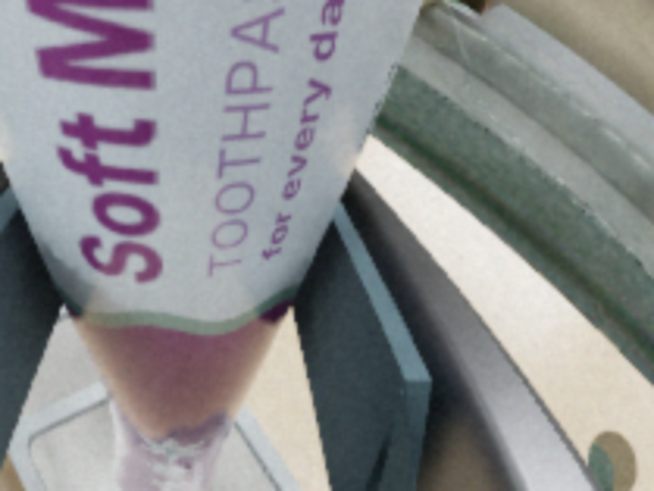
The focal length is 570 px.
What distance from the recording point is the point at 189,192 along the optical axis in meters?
0.043

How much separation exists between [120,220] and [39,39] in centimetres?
1.7

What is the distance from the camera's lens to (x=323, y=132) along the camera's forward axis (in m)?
0.045

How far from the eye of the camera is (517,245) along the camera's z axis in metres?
1.289

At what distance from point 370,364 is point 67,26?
3.4 centimetres

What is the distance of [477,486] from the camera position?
3.2 centimetres

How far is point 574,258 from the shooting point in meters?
1.322

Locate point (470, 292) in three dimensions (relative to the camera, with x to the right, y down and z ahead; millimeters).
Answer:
(102, 32, 392)

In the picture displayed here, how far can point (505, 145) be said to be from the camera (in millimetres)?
1497

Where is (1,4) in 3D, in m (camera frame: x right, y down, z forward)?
(-0.020, -0.016, 0.031)

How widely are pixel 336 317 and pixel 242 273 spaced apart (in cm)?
1.1

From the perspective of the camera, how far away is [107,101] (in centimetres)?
3.6

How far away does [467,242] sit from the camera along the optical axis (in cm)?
41.8

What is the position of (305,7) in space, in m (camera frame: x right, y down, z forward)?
(-0.001, -0.016, 0.036)

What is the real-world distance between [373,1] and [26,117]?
0.089 ft

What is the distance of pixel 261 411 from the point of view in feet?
0.995
